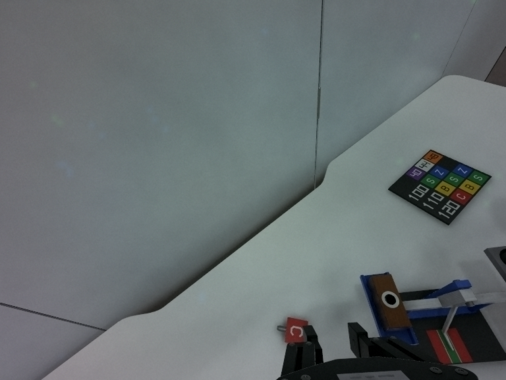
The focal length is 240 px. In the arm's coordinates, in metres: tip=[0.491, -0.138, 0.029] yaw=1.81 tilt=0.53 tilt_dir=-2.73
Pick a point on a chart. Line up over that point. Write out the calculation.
Chart: at (451, 185)
Where the gripper would land: (321, 351)
Error right in the picture ≈ 0.239 m
Error up in the picture ≈ 0.196 m
Picture right, in the arm's axes = (cos(yaw), sin(yaw)) = (cos(1.81), sin(1.81)) = (-0.237, 0.972)
Picture up, in the arm's axes = (-sin(yaw), cos(yaw)) = (-0.972, -0.237)
Move = error right × picture right + error up × picture up = 0.239 × (-0.237, 0.972) + 0.196 × (-0.972, -0.237) = (-0.247, 0.186) m
Target = tip + move = (0.491, -0.138) + (-0.247, 0.186) = (0.244, 0.048) m
Length of the move = √((-0.247)² + 0.186²) = 0.309 m
Already lined up (within 0.02 m)? 0.309 ≥ 0.02, so no
